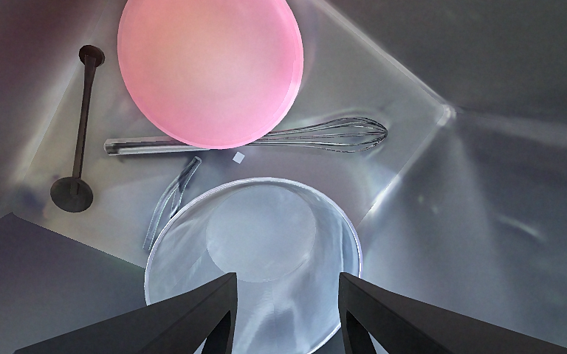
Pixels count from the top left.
[INFO] the dark brown spoon seen at (61, 190) range from camera: 395 millimeters
[INFO] d(point (390, 114), point (440, 257)): 197 millimeters
[INFO] viewer distance to the metal whisk seen at (385, 133): 421 millimeters
[INFO] point (390, 114) depth from viewpoint: 437 millimeters
[INFO] point (440, 257) observed depth: 346 millimeters
